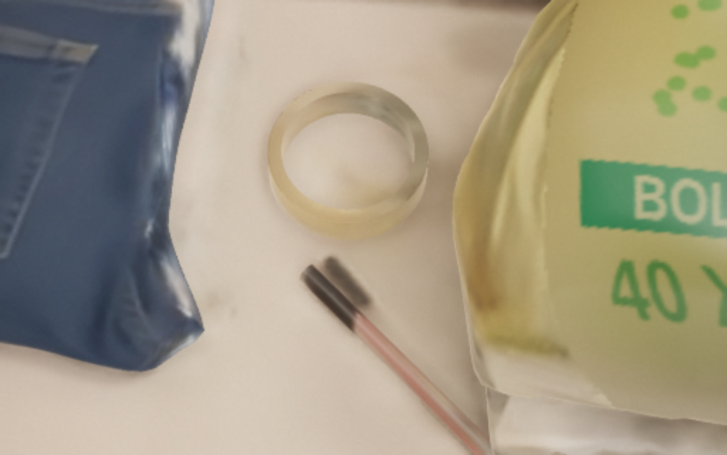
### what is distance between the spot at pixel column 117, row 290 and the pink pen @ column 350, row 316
0.128 m

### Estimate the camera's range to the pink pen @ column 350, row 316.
0.924 m

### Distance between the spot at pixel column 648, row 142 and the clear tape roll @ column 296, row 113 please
0.251 m

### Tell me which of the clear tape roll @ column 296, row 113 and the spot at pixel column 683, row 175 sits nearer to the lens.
The spot at pixel column 683, row 175

